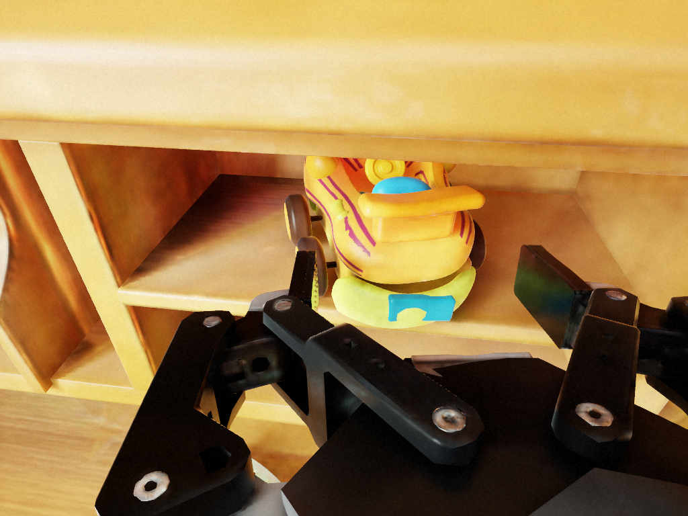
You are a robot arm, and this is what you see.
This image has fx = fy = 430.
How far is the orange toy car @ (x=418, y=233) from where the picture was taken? 16.6 cm
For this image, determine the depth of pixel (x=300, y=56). 8.0 cm
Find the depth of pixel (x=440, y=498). 6.7 cm
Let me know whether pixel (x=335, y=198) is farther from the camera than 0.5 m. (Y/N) N
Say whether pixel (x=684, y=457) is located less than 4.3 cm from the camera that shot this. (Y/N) N
